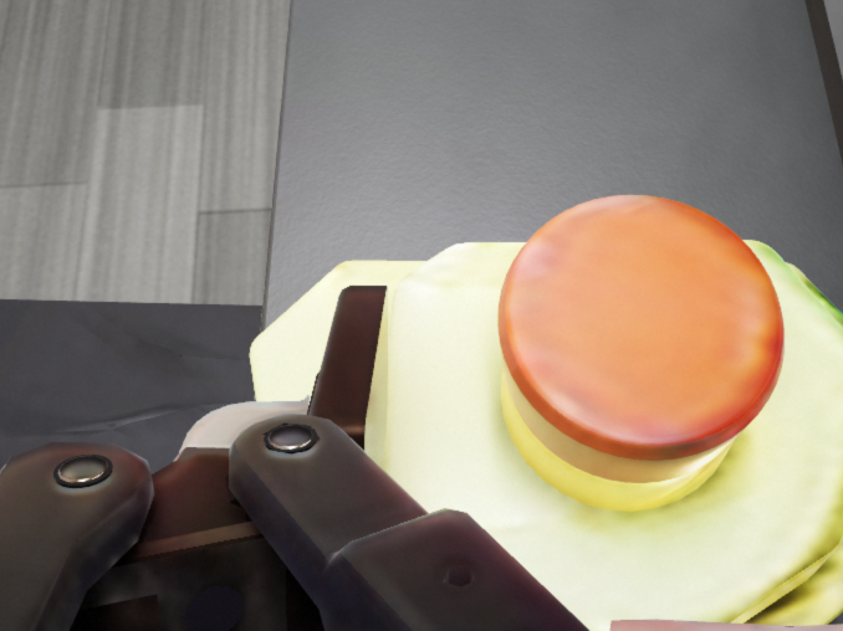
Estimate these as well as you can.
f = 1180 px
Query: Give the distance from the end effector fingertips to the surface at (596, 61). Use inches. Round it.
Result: about 7in
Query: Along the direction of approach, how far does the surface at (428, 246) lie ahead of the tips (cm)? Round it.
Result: about 12cm
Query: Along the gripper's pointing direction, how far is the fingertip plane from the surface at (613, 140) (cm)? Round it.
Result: about 15cm
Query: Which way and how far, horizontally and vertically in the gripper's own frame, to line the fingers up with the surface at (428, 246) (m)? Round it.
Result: left by 0.04m and down by 0.04m
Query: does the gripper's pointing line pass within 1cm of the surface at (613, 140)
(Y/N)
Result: N
